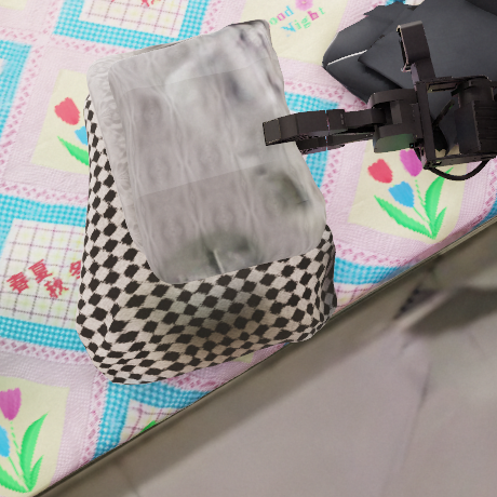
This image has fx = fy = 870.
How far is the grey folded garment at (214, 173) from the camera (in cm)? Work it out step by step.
True span ≈ 27.8 cm
Endpoints: (177, 41), (241, 269)
Apparent span = √((241 − 177)² + (269 − 41)²) = 237 px
Distance from the camera = focal length × true span ÷ apparent span = 870 × 27.8 ÷ 237 = 102.1 cm
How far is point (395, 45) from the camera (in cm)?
131.6
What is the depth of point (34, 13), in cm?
135.1
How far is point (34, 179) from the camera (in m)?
1.308
